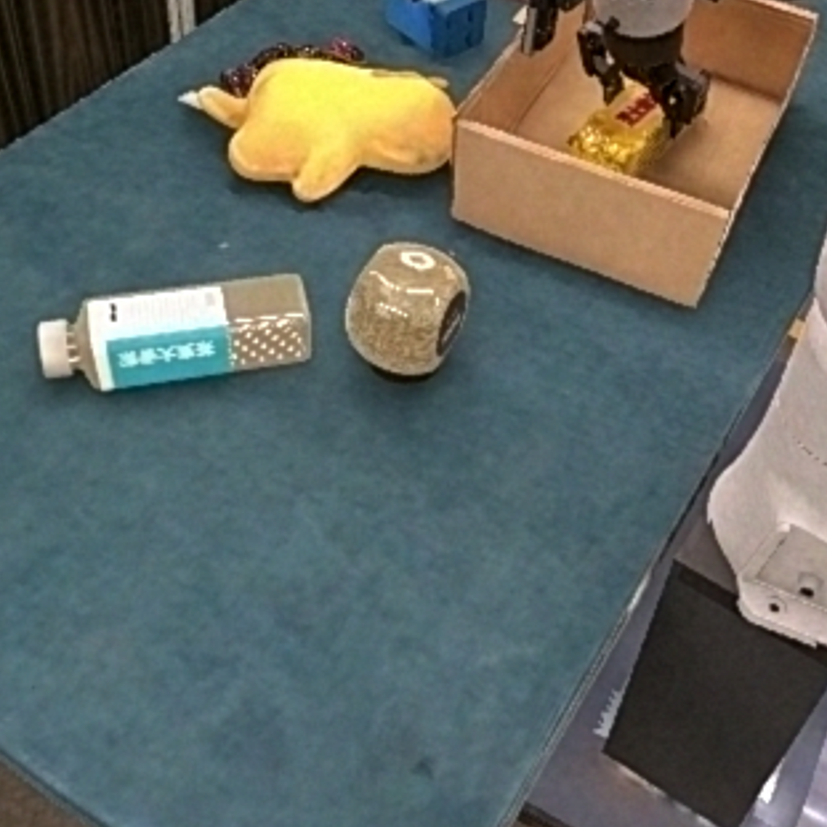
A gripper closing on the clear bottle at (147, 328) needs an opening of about 7.1 cm.
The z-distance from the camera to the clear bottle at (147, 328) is 88.9 cm.
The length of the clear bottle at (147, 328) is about 18.1 cm.
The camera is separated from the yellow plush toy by 106.1 cm.
